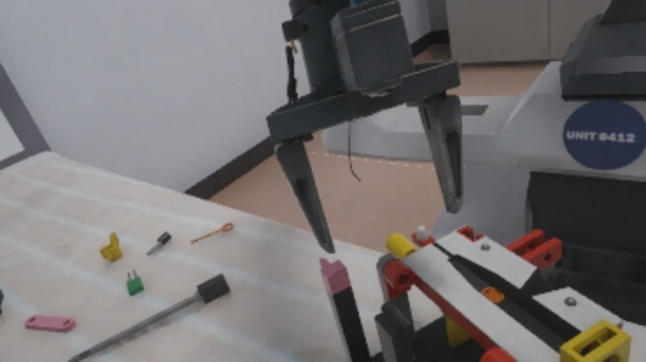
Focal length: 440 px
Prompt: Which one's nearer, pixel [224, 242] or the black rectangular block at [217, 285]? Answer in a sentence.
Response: Of the black rectangular block at [217, 285] and pixel [224, 242], the one nearer the lens is the black rectangular block at [217, 285].

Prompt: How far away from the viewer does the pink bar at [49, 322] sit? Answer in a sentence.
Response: From the viewpoint of this photo, the pink bar at [49, 322] is 53.0 cm away.

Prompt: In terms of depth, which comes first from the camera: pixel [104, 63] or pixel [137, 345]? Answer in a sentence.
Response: Between pixel [104, 63] and pixel [137, 345], the lens is nearest to pixel [137, 345].

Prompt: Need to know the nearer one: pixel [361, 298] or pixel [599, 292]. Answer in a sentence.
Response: Of pixel [599, 292] and pixel [361, 298], the one nearer the lens is pixel [361, 298].

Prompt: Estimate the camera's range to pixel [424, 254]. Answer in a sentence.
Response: The camera depth at pixel [424, 254] is 34.7 cm.

